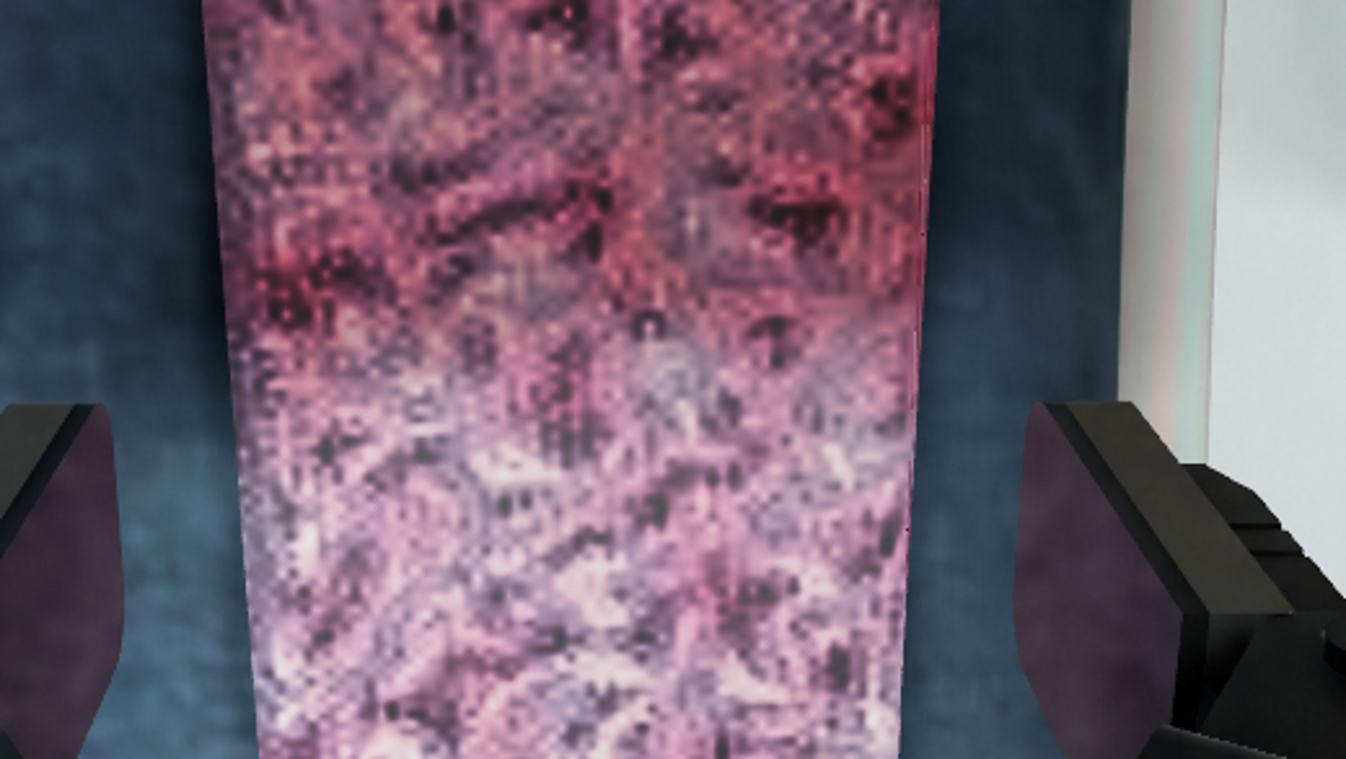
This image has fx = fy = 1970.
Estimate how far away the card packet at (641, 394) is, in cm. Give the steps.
Physical size: about 5.9 cm
Edge pixels: (233, 399), (918, 391)
Size in the image = sqrt((918 - 233)^2 + (399 - 391)^2) = 685 px
Distance = focal length * physical size / size in the image = 1970 * 5.9 / 685 = 17.0 cm
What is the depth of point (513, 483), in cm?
17.2
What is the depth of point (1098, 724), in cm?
13.2
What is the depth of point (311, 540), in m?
0.17
